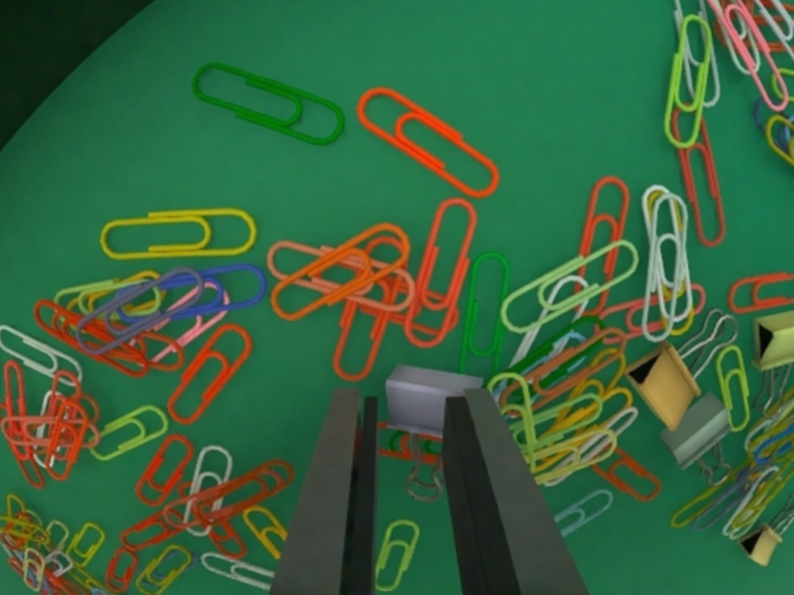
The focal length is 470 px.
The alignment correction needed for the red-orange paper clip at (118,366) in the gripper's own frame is 6 centimetres left and 0 centimetres up.
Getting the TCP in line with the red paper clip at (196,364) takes 4 centimetres left and 0 centimetres up.
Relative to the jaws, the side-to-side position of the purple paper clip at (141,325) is 5 centimetres left.
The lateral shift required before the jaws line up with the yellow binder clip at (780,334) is 8 centimetres right.
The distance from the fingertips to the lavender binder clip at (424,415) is 1 centimetre.
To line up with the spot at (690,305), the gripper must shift right.
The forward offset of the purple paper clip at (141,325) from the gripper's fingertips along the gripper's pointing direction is 1 centimetre.
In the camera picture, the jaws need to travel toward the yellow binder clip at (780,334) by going up.
